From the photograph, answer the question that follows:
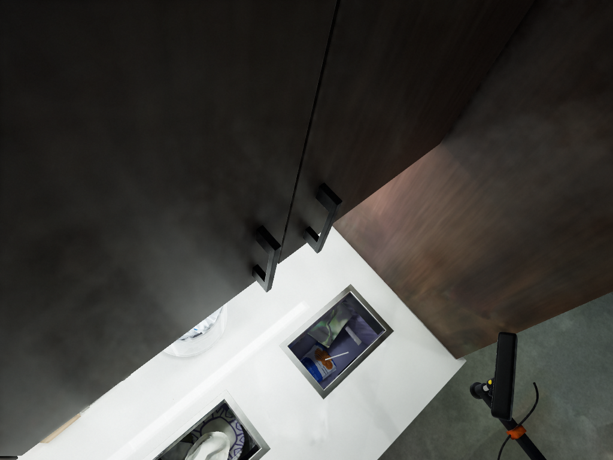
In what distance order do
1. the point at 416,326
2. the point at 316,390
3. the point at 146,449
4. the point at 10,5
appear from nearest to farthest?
the point at 10,5
the point at 146,449
the point at 316,390
the point at 416,326

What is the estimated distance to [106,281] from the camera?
377 millimetres

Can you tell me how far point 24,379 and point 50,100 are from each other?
31.1 centimetres

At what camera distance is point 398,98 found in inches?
20.90

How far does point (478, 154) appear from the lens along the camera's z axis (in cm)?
84.2

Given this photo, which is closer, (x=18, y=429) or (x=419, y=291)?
(x=18, y=429)

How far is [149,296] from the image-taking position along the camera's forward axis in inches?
18.22

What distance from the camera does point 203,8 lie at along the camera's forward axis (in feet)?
0.757

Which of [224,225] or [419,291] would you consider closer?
[224,225]

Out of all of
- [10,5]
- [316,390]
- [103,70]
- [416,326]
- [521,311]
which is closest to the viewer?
[10,5]

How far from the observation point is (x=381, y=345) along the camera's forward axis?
1.315 metres

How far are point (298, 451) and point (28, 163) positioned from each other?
111.5 centimetres

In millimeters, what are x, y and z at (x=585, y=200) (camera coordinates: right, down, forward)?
(446, -47, 727)

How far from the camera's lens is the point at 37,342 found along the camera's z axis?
37.5 cm

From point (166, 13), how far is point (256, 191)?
24.2cm

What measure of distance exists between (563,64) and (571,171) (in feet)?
0.564

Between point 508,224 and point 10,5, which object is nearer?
point 10,5

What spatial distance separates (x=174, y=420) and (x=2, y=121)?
43.61 inches

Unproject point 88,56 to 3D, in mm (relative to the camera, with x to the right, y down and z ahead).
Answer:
(-99, -79, 206)

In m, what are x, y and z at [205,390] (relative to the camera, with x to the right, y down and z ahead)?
(-0.265, 0.421, 1.194)

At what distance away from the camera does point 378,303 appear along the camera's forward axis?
1.372 metres

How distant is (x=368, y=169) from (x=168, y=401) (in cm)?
85.4

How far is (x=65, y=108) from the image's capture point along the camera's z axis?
0.219 metres
